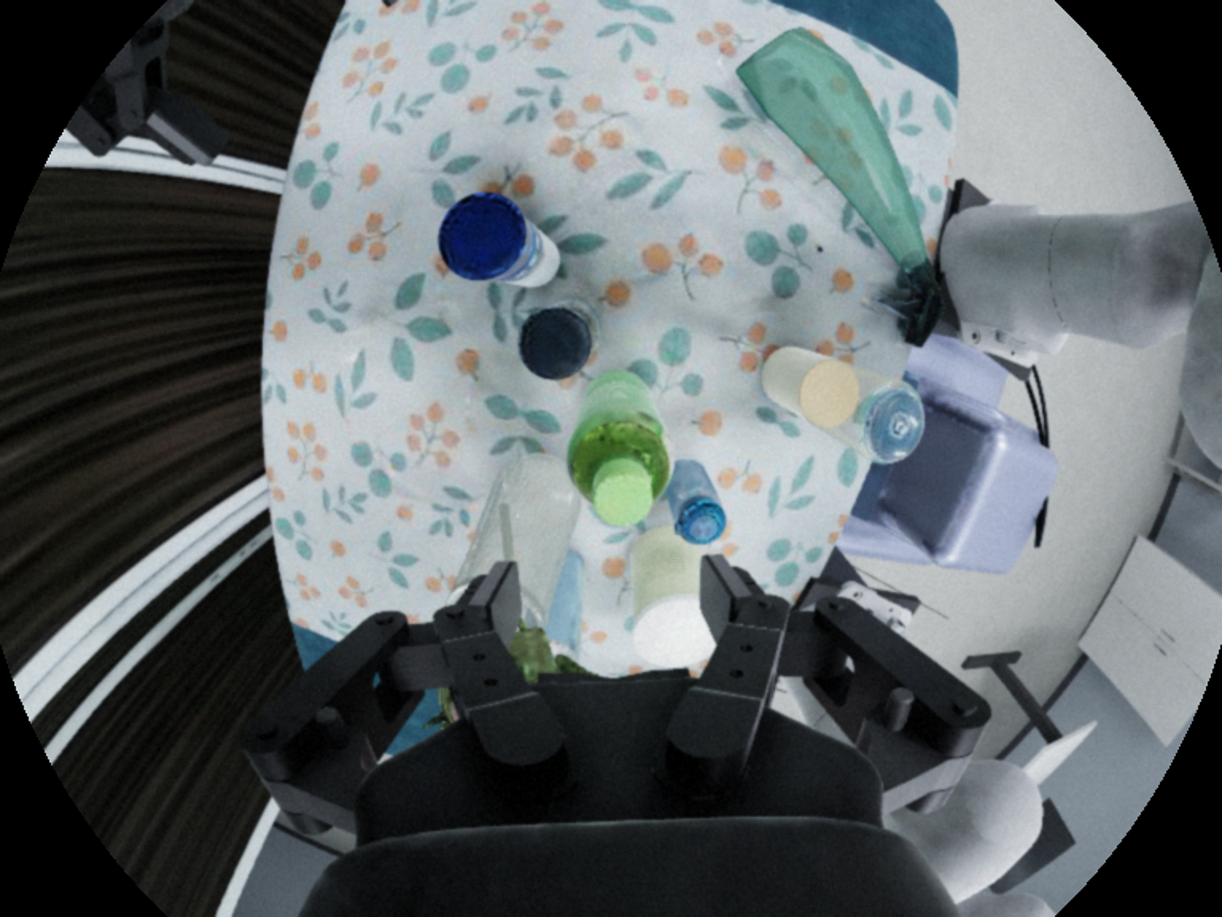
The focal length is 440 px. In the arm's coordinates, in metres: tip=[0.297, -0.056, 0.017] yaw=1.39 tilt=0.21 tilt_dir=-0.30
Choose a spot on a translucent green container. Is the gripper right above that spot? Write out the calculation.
Translucent green container: at (823, 88)
Going straight down, the gripper lands at: (610, 505)
Gap right in the image ≈ 0.168 m
Gap up in the image ≈ 0.278 m
Image right, in the arm's axes = (cos(yaw), sin(yaw)) = (cos(1.39), sin(1.39)) = (0.180, 0.984)
Image up, in the arm's axes = (-sin(yaw), cos(yaw)) = (-0.984, 0.180)
Move = gap right × image right + gap up × image up = 0.168 × (0.180, 0.984) + 0.278 × (-0.984, 0.180) = (-0.243, 0.215) m
New position = tip + move = (0.297, -0.056) + (-0.243, 0.215) = (0.054, 0.159) m
Distance to move = √((-0.243)² + 0.215²) = 0.324 m
Lined up (within 0.02 m)? 0.324 ≥ 0.02, so no
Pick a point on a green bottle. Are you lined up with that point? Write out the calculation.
Green bottle: at (618, 398)
Going straight down, the gripper lands at: (610, 505)
Gap right in the image ≈ 0.005 m
Gap up in the image ≈ 0.033 m
Image right, in the arm's axes = (cos(yaw), sin(yaw)) = (cos(1.39), sin(1.39)) = (0.180, 0.984)
Image up, in the arm's axes = (-sin(yaw), cos(yaw)) = (-0.984, 0.180)
Move = gap right × image right + gap up × image up = 0.005 × (0.180, 0.984) + 0.033 × (-0.984, 0.180) = (-0.032, 0.011) m
New position = tip + move = (0.297, -0.056) + (-0.032, 0.011) = (0.265, -0.045) m
Distance to move = √((-0.032)² + 0.011²) = 0.034 m
Lined up (within 0.02 m)? 0.034 ≥ 0.02, so no
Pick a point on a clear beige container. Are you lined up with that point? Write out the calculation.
Clear beige container: at (836, 409)
Going straight down, the gripper lands at: (610, 505)
Gap right in the image ≈ 0.146 m
Gap up in the image ≈ 0.031 m
Image right, in the arm's axes = (cos(yaw), sin(yaw)) = (cos(1.39), sin(1.39)) = (0.180, 0.984)
Image up, in the arm's axes = (-sin(yaw), cos(yaw)) = (-0.984, 0.180)
Move = gap right × image right + gap up × image up = 0.146 × (0.180, 0.984) + 0.031 × (-0.984, 0.180) = (-0.004, 0.149) m
New position = tip + move = (0.297, -0.056) + (-0.004, 0.149) = (0.293, 0.093) m
Distance to move = √((-0.004)² + 0.149²) = 0.149 m
Lined up (within 0.02 m)? 0.149 ≥ 0.02, so no
